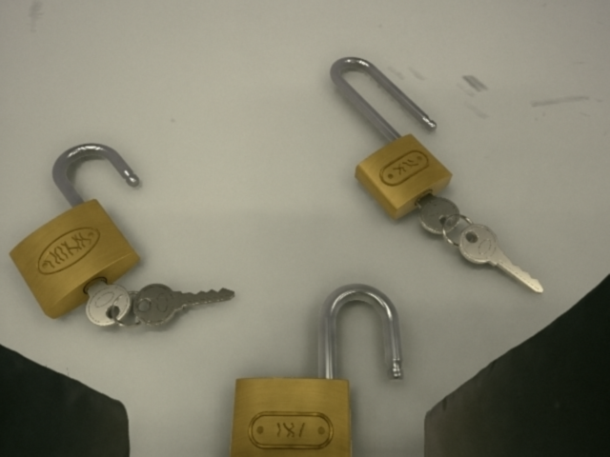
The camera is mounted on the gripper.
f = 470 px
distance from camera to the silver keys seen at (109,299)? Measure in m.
0.168

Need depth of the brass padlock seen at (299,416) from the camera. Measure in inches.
5.6

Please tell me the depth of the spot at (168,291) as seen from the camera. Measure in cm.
17.0

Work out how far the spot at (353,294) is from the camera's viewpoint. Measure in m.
0.167

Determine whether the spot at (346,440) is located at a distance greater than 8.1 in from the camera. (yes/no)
no

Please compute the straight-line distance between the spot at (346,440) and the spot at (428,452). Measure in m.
0.051

